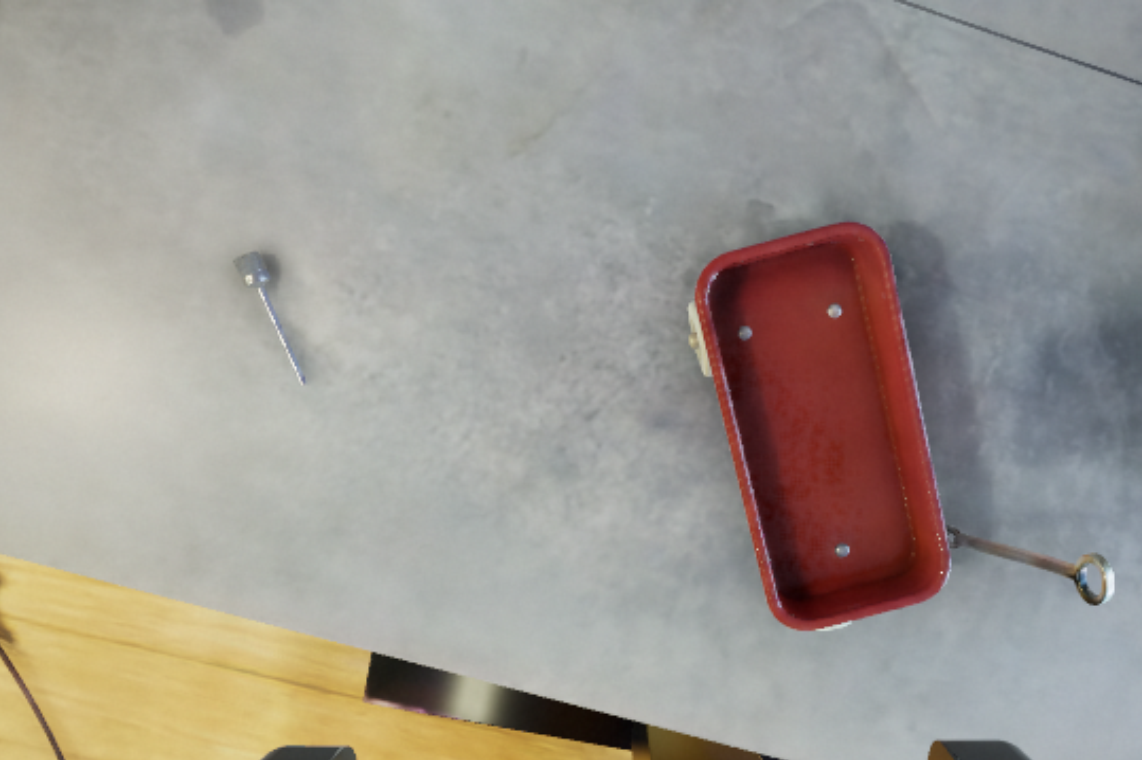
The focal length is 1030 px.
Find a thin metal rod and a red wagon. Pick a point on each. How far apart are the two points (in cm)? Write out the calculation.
Thin metal rod: at (246, 263), depth: about 28.2 cm
Red wagon: at (799, 439), depth: about 28.0 cm
Gap across the image: about 15.8 cm
Depth gap = 28.2 - 28.0 = 0.2 cm
Total distance = sqrt(gap across the image^2 + depth gap^2) = sqrt(15.8^2 + 0.2^2) = 15.8 cm
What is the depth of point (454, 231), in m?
0.29
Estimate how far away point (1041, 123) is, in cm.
29.3
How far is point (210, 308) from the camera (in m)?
0.29
